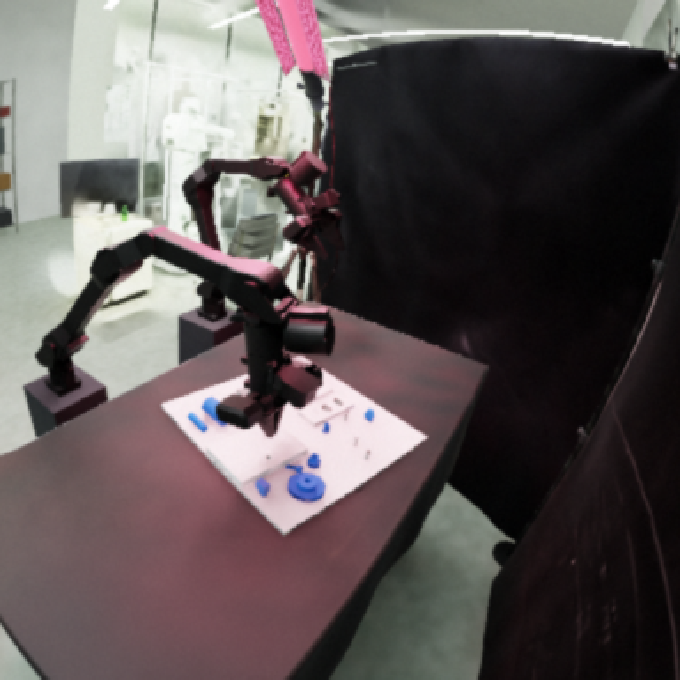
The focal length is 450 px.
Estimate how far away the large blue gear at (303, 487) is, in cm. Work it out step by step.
Real size ~ 6.3 cm
Opposite edges: (286, 487), (325, 487)
Size in the image = 325 - 286 = 39 px
Distance = focal length * real size / size in the image = 450 * 6.3 / 39 = 72.7 cm
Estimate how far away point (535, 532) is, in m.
1.112
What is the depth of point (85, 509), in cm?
61.0
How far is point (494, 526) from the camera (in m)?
1.556
